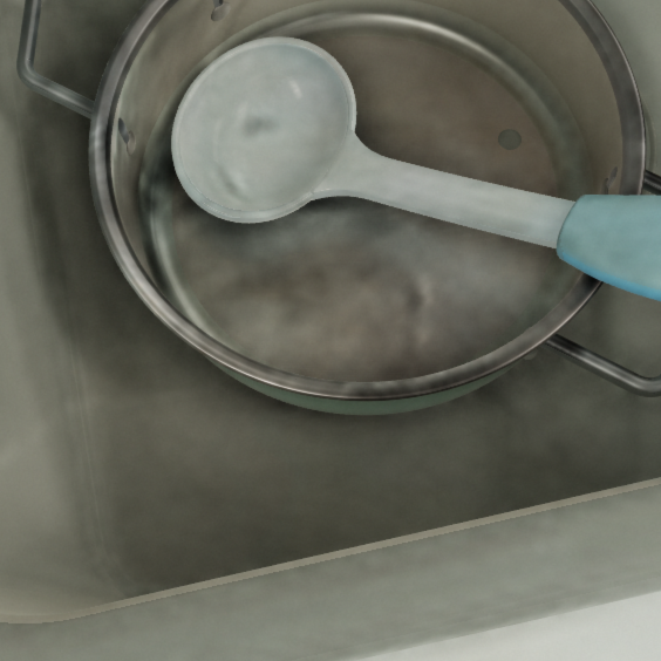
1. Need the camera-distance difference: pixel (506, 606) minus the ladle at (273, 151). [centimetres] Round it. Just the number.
-9
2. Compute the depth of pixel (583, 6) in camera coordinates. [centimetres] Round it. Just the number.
24
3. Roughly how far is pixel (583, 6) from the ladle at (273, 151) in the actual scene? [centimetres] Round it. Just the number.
7
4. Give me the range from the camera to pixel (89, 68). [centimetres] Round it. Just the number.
27
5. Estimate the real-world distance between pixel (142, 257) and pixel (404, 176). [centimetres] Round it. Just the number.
5
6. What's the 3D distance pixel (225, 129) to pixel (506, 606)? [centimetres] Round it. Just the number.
13
